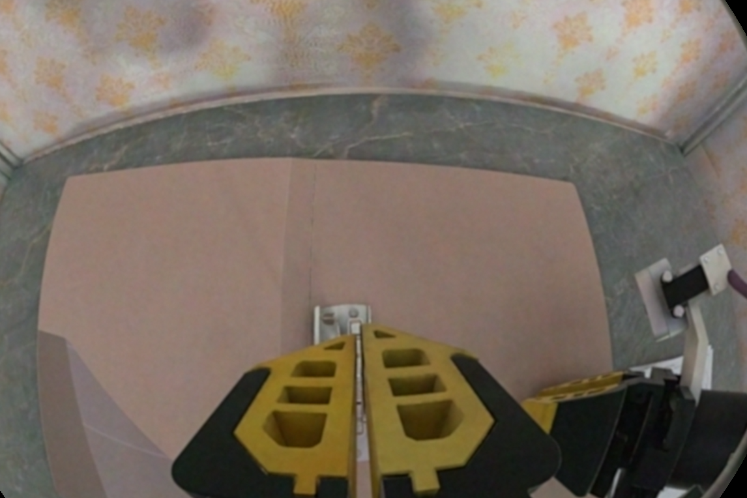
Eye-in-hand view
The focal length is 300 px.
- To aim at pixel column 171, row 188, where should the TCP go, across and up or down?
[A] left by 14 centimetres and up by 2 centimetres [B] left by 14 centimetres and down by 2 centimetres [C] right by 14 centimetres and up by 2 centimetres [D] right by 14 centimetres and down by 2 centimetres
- A
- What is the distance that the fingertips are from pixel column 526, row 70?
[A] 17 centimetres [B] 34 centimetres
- B
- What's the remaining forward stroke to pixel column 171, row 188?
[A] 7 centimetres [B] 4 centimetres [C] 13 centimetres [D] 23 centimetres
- C
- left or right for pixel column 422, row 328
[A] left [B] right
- B
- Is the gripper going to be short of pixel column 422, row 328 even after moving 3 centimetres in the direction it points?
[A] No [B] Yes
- B
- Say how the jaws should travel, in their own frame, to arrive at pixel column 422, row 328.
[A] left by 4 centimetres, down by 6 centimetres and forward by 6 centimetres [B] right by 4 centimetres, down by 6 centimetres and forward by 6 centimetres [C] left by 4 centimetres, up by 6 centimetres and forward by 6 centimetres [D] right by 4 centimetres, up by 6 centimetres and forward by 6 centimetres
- B
